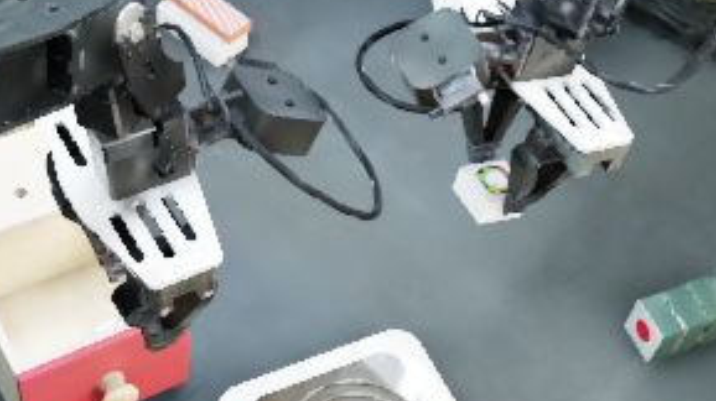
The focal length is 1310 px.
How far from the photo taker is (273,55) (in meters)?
1.132

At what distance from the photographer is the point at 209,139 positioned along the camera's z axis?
708 mm

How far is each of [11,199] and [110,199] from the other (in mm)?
188

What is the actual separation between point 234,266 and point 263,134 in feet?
0.978

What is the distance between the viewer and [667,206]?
1084 mm

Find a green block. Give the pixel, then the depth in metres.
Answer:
(655, 340), 0.964 metres

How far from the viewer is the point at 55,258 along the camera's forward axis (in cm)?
93.7

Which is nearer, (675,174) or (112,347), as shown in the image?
(112,347)

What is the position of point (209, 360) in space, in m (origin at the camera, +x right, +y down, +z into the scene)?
(-0.106, 0.114, 0.939)

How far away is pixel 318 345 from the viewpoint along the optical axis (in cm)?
95.8

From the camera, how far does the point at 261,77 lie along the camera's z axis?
0.733 m

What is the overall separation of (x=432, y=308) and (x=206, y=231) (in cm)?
33.3

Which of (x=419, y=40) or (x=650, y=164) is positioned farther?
(x=650, y=164)

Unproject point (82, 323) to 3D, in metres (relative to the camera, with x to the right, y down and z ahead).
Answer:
(-0.193, 0.087, 0.930)

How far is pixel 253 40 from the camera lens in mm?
1140

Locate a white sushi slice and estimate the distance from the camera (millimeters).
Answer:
(484, 201), 886 millimeters

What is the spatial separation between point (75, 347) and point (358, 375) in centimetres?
19.7

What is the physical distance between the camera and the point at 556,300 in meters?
1.010

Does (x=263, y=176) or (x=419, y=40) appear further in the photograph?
(x=263, y=176)
